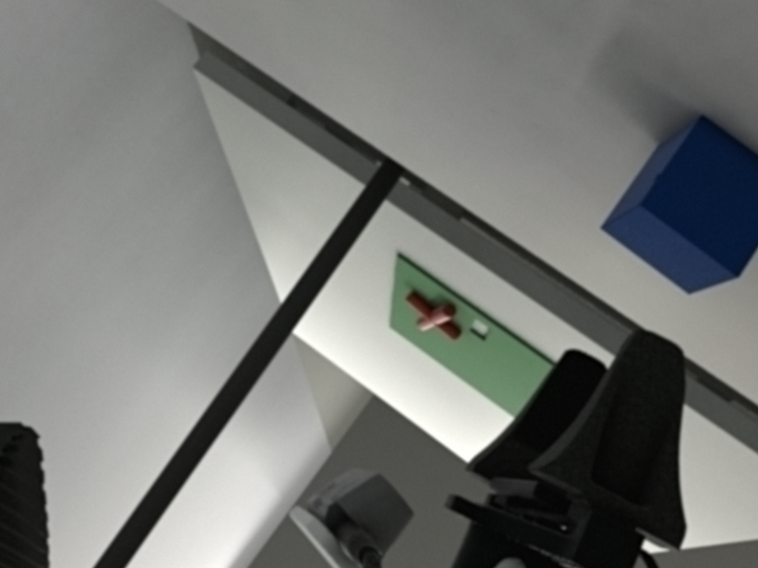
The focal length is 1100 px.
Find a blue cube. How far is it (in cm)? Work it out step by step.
Location: (707, 234)
Endpoints: (655, 269), (746, 146)
Size in pixels = √((746 − 655)² + (269 − 146)²) = 153 px
Actual size ≈ 6.7 cm
Distance from the camera = focal length × actual size ÷ size in pixels = 1100 × 6.7 ÷ 153 = 48.2 cm
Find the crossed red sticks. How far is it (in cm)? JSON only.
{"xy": [444, 314], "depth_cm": 95.6}
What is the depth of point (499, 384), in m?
1.104
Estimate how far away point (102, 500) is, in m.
1.641
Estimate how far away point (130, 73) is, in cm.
89.1
